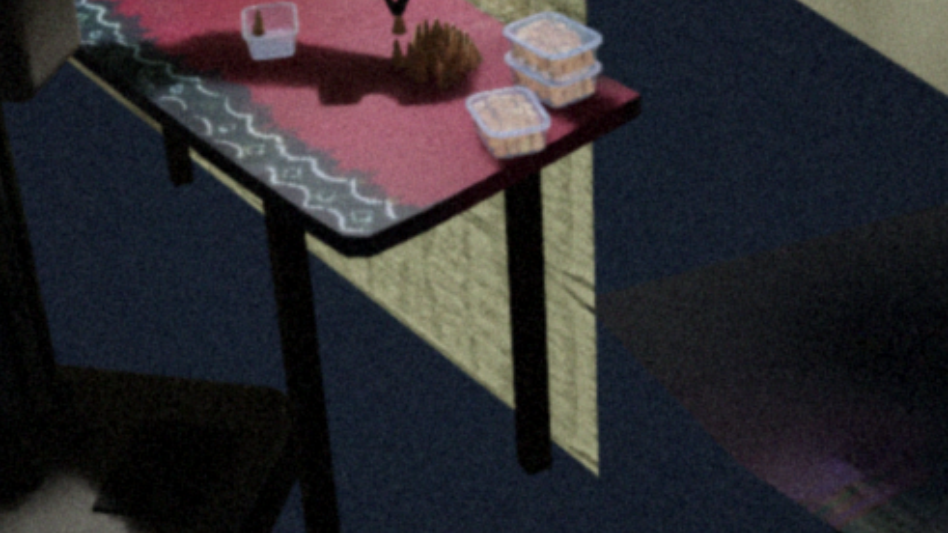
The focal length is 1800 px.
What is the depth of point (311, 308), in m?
2.357
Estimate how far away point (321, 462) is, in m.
2.486
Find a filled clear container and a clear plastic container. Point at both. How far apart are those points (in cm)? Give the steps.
Filled clear container: at (566, 64), depth ≈ 226.4 cm
Clear plastic container: at (273, 20), depth ≈ 254.6 cm
Offset in the image plane ≈ 40.0 cm
Depth offset = 254.6 - 226.4 = 28.2 cm
Total distance = √(offset in the image plane² + depth offset²) = √(40.0² + 28.2²) = 48.9 cm
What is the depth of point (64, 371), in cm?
274.0
